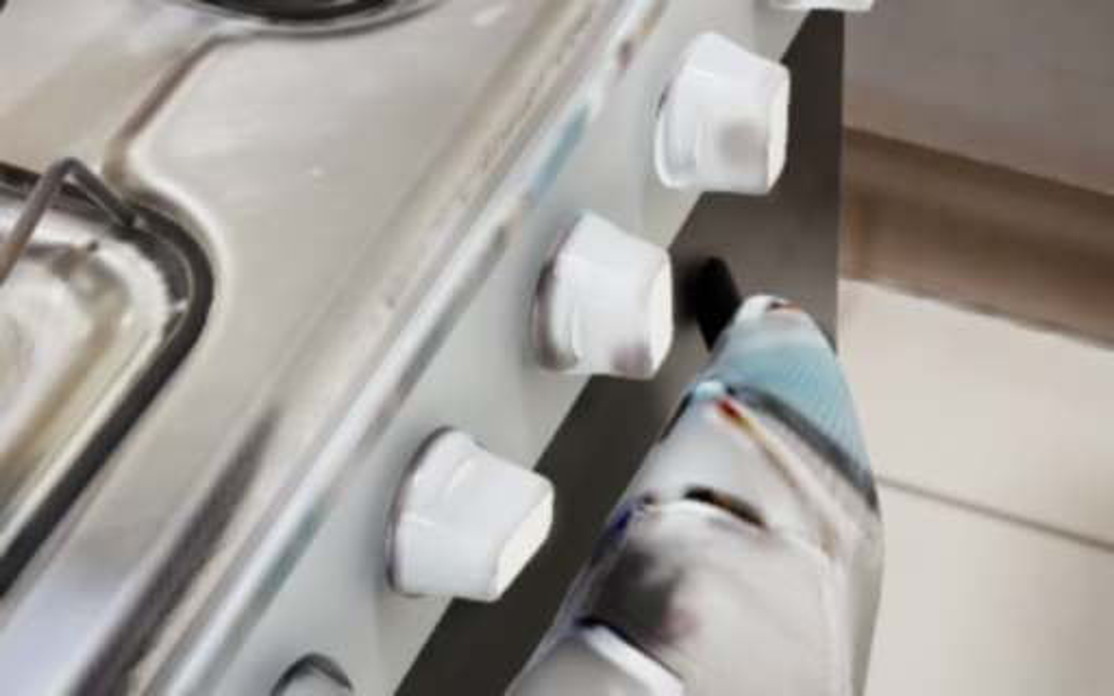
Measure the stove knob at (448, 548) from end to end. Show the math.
True span ≈ 3.4 cm
Endpoints: (418, 600), (502, 456)
Span in pixels = sqrt((502 - 418)^2 + (600 - 456)^2) = 167 px
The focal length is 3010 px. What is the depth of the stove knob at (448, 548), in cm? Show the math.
Depth = focal length * true span / span in pixels = 3010 * 3.4 / 167 = 61.3 cm
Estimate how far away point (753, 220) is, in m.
0.813
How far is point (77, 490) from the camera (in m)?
0.545
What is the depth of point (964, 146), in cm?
153.8
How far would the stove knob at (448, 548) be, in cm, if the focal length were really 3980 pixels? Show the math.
Depth = focal length * true span / span in pixels = 3980 * 3.4 / 167 = 81.0 cm
